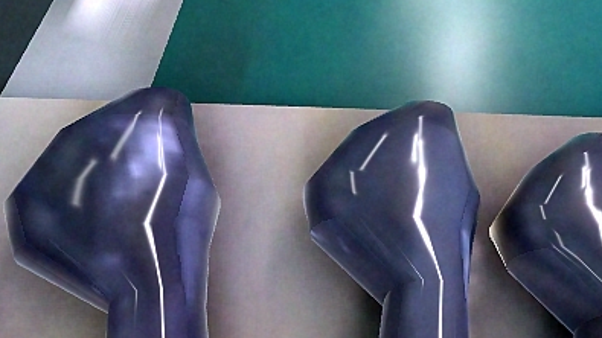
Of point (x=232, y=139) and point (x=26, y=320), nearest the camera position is point (x=26, y=320).
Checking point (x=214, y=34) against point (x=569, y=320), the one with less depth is point (x=569, y=320).
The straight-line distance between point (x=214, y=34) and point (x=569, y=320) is 11.4 cm.
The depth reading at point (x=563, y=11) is 18.0 cm.
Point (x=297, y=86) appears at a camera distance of 15.7 cm.
